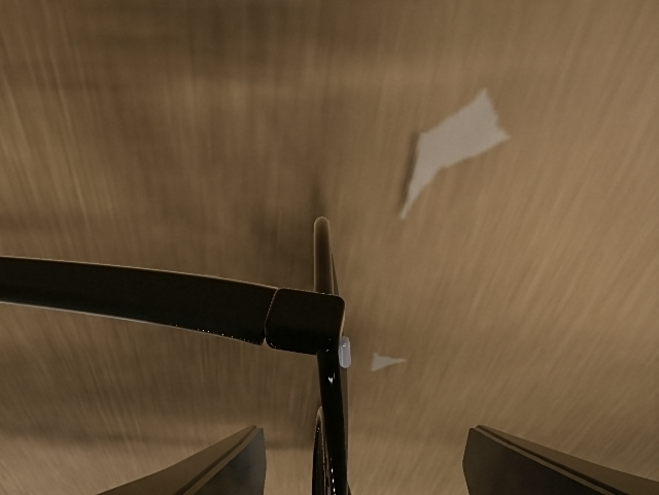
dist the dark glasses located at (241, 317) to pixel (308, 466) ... 15.7 centimetres
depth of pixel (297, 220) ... 12.0 centimetres
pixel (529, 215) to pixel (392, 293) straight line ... 4.0 centimetres
